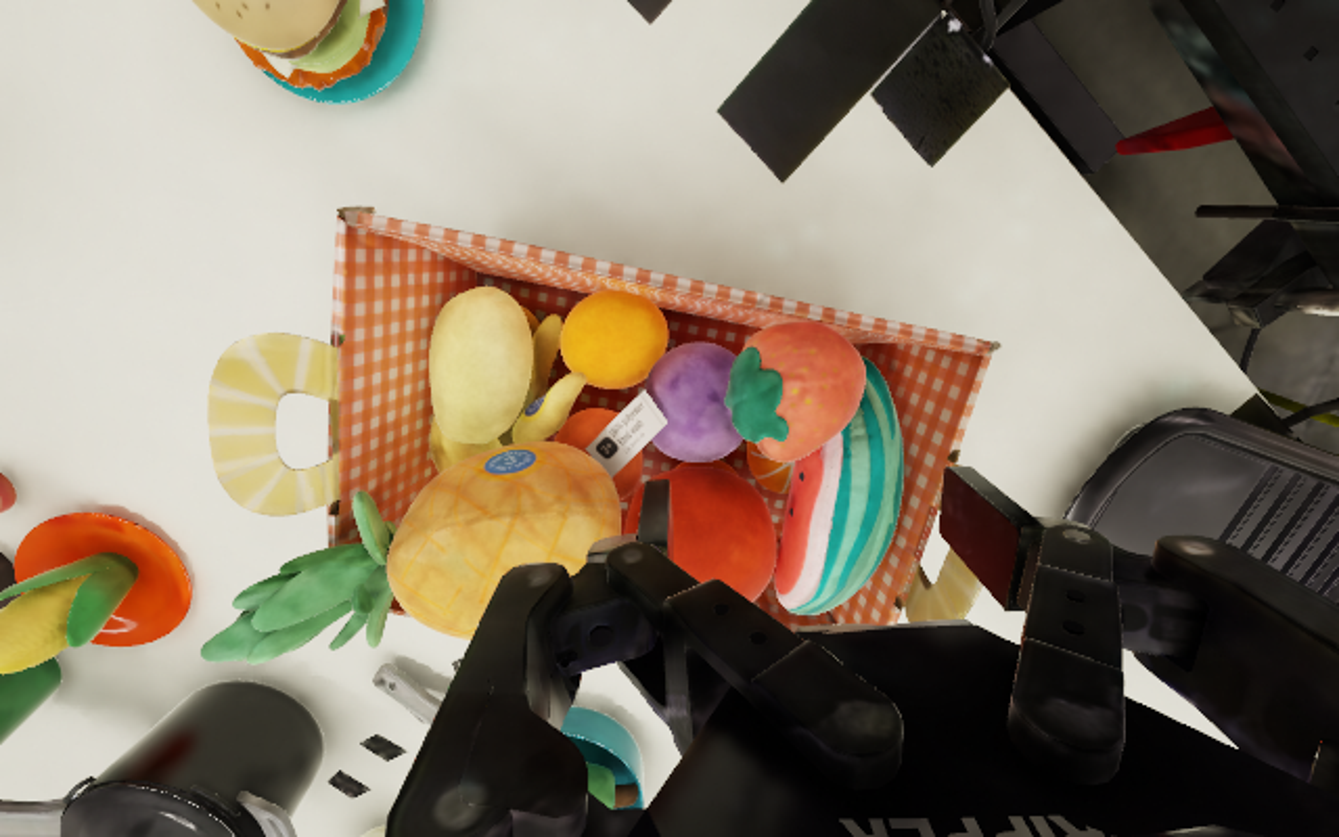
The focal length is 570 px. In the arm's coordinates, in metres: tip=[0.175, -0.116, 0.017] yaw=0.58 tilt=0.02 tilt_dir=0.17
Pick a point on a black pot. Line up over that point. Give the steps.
Black pot: pixel (216, 752)
Spot straight below the gripper: (770, 434)
Error right in the image: about -0.331 m
Error up in the image: about -0.213 m
Image right, in the arm's axes = (cos(yaw), sin(yaw)) = (cos(0.58), sin(0.58)) = (0.836, 0.548)
Image up, in the arm's axes = (-sin(yaw), cos(yaw)) = (-0.548, 0.836)
Move = error right * image right + error up * image up = -0.331 * (0.836, 0.548) + (-0.213) * (-0.548, 0.836) = (-0.160, -0.359) m
Goal = tip + move = (0.175, -0.116) + (-0.160, -0.359) = (0.015, -0.475) m
Length of the move = sqrt((-0.160)^2 + (-0.359)^2) = 0.393 m
Lined up to begin with (within 0.02 m)? 0.393 >= 0.02, so no
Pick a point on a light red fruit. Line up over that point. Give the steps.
Light red fruit: pixel (798, 377)
Spot straight below the gripper: (770, 434)
Error right in the image: about 0.009 m
Error up in the image: about 0.023 m
Image right, in the arm's axes = (cos(yaw), sin(yaw)) = (cos(0.58), sin(0.58)) = (0.836, 0.548)
Image up, in the arm's axes = (-sin(yaw), cos(yaw)) = (-0.548, 0.836)
Move = error right * image right + error up * image up = 0.009 * (0.836, 0.548) + 0.023 * (-0.548, 0.836) = (-0.005, 0.024) m
Goal = tip + move = (0.175, -0.116) + (-0.005, 0.024) = (0.170, -0.092) m
Length of the move = sqrt((-0.005)^2 + 0.024^2) = 0.025 m
Lined up to begin with (within 0.02 m)? 0.025 >= 0.02, so no
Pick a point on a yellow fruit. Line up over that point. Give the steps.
Yellow fruit: pixel (511, 404)
Spot straight below the gripper: (770, 434)
Error right in the image: about -0.115 m
Error up in the image: about 0.001 m
Image right, in the arm's axes = (cos(yaw), sin(yaw)) = (cos(0.58), sin(0.58)) = (0.836, 0.548)
Image up, in the arm's axes = (-sin(yaw), cos(yaw)) = (-0.548, 0.836)
Move = error right * image right + error up * image up = -0.115 * (0.836, 0.548) + 0.001 * (-0.548, 0.836) = (-0.097, -0.062) m
Goal = tip + move = (0.175, -0.116) + (-0.097, -0.062) = (0.078, -0.178) m
Length of the move = sqrt((-0.097)^2 + (-0.062)^2) = 0.115 m
Lined up to begin with (within 0.02 m)? 0.115 >= 0.02, so no
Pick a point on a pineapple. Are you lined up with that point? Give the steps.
Pineapple: pixel (450, 563)
Spot straight below the gripper: (770, 434)
Error right in the image: about -0.126 m
Error up in the image: about -0.042 m
Image right, in the arm's axes = (cos(yaw), sin(yaw)) = (cos(0.58), sin(0.58)) = (0.836, 0.548)
Image up, in the arm's axes = (-sin(yaw), cos(yaw)) = (-0.548, 0.836)
Move = error right * image right + error up * image up = -0.126 * (0.836, 0.548) + (-0.042) * (-0.548, 0.836) = (-0.082, -0.104) m
Goal = tip + move = (0.175, -0.116) + (-0.082, -0.104) = (0.093, -0.220) m
Length of the move = sqrt((-0.082)^2 + (-0.104)^2) = 0.132 m
Lined up (within 0.02 m)? 0.132 >= 0.02, so no
